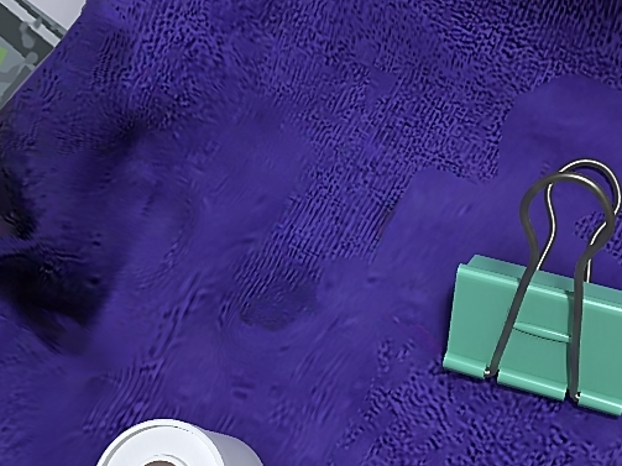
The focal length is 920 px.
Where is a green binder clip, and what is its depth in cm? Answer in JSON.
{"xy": [538, 330], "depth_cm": 19.4}
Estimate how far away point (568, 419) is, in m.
0.20
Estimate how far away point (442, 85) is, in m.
0.23
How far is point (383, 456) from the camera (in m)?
0.21
